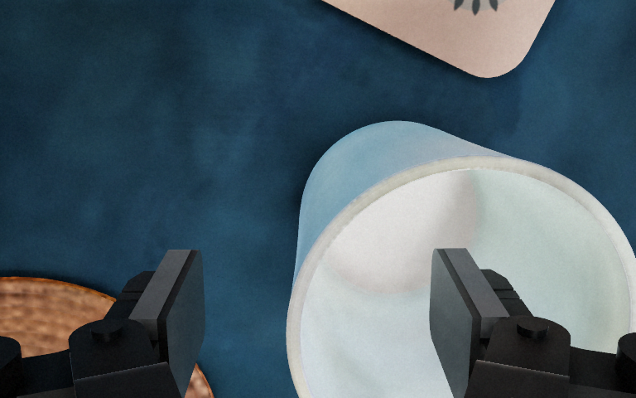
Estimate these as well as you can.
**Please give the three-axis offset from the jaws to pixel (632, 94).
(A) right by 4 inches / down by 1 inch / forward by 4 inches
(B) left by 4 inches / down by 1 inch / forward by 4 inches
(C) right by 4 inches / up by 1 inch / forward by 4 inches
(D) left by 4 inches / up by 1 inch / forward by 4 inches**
C

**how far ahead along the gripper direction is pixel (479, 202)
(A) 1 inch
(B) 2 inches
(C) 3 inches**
C

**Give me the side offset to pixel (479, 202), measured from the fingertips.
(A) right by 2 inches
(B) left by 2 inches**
A

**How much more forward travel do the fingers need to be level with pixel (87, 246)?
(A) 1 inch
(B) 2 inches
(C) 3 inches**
C

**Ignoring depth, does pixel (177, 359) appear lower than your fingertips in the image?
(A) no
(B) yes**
B

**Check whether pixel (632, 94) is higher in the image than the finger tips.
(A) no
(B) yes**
B

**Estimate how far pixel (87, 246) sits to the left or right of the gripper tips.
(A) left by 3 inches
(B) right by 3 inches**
A

